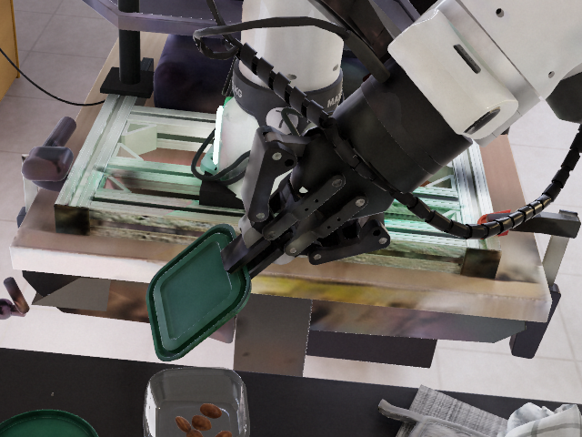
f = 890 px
What distance separates the spot at (252, 232) from the camera (inches)? No need to be exact. Just the number. 23
Please report the distance between the lens and the spot at (446, 72). I need it in inches. No need to be exact. Just the number. 19
The green lid at (213, 294) is how far from the camera (inches)? No need to be exact. Just the number. 24
Depth estimate for the spot at (161, 106), please. I need it in inches. No need to be exact. Just the number. 47
Work out whether the spot at (454, 17) or the spot at (268, 360) is the more distant one. spot at (268, 360)
Which of these two is further from the camera: the spot at (207, 79), the spot at (74, 417)? spot at (207, 79)
Say how far the green lid at (213, 294) is from the spot at (74, 417). I need it in inches. No need to be exact. Just the number. 6
